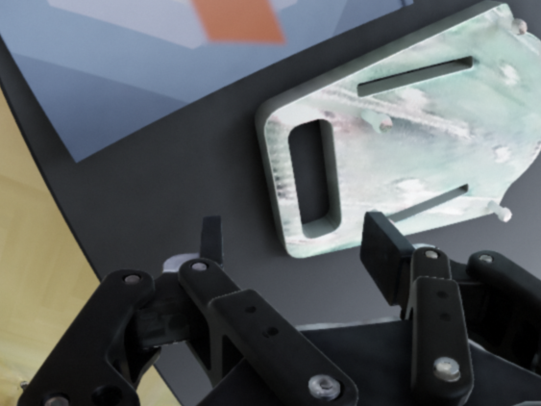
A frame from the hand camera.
The camera's distance to the flat board at <375, 147> comes out to 28.3cm.
The actual distance between the flat board at <375, 147> and the spot at pixel <131, 264> is close to 18.8cm.
The spot at pixel <536, 338> appears at a camera distance of 11.1cm.
The estimated depth of the spot at pixel <533, 334> from the camera is 11.2cm.
The photo places the spot at pixel <131, 264> at a depth of 29.1cm.
The spot at pixel <127, 193> is at a depth of 26.4cm.
The camera is separated from the spot at pixel <80, 233> by 26.7cm.
Measured from the camera, the closer of the spot at pixel <411, 403> and the spot at pixel <538, 86> is the spot at pixel <411, 403>.
